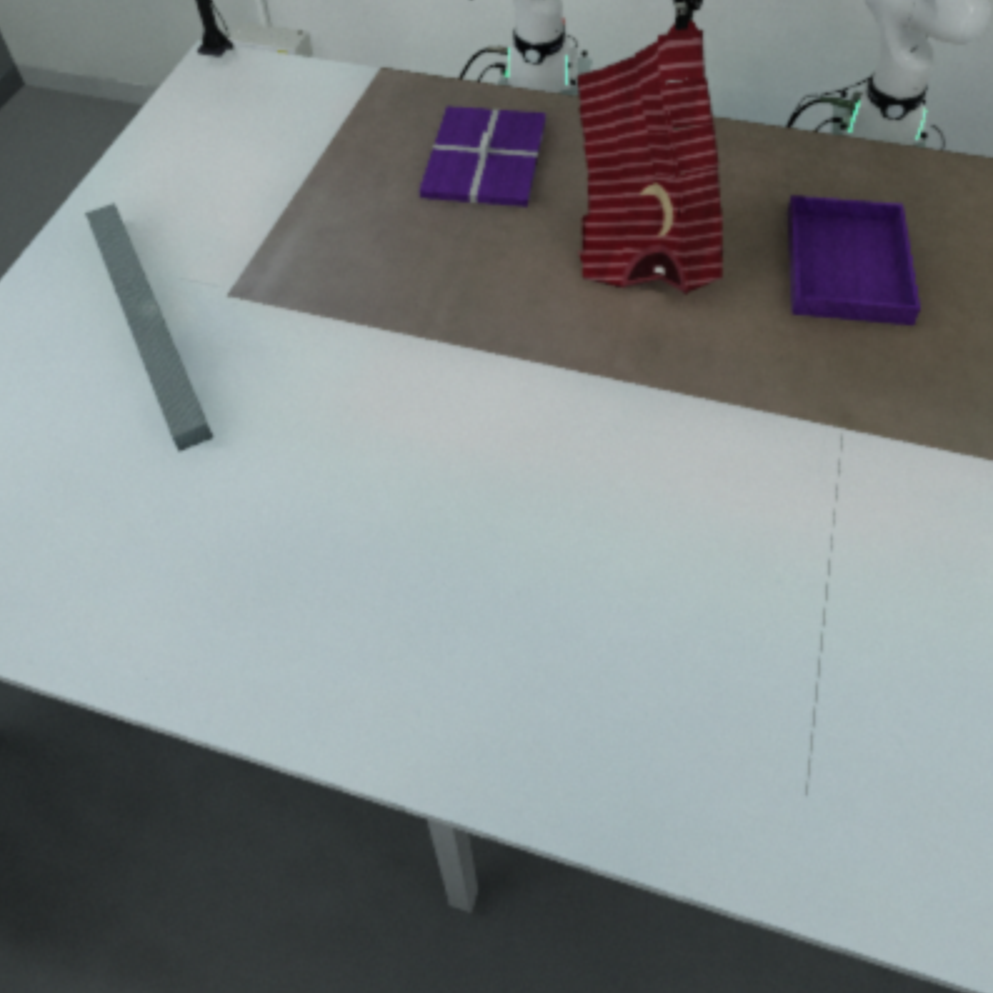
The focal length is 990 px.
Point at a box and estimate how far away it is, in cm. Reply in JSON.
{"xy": [866, 256], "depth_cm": 188.6}
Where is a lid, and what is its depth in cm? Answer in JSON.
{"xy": [466, 141], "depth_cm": 213.7}
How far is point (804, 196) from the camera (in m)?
1.95
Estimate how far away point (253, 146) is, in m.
2.19
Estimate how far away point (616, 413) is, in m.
1.67
